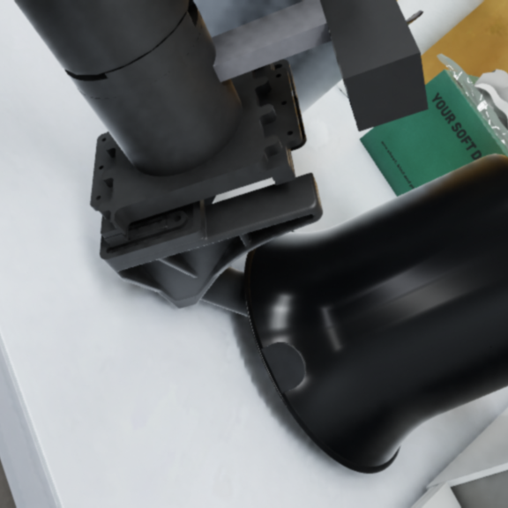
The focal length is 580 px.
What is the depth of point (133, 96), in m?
0.21
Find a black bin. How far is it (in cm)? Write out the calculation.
Pixel: (439, 258)
Opposite edges: (377, 205), (456, 407)
Span in pixels = sqrt((456 - 377)^2 + (407 - 205)^2) = 217 px
True span ≈ 12.7 cm
Depth = focal length * true span / span in pixels = 580 * 12.7 / 217 = 33.9 cm
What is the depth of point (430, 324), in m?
0.31
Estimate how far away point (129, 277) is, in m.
0.28
